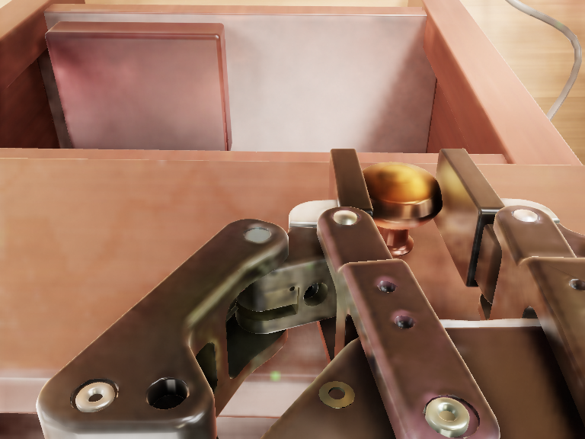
Q1. Is the point at (30, 62) or the point at (24, 239) the nearer one? Reply in plain English.
A1. The point at (24, 239) is closest.

Q2. depth from camera for the point at (429, 232)
Reply in plain English.
A2. Around 0.183 meters.

Q3. In this photo, does the point at (34, 335) lie less than 0.4 meters from the point the shot was taken from?
A3. yes

Q4. what is distance of the point at (285, 221) to the camera
Reply in plain English.
A4. Around 0.188 meters.

Q5. what depth is the point at (169, 260) at
Reply in plain English.
A5. It's 0.172 meters away.

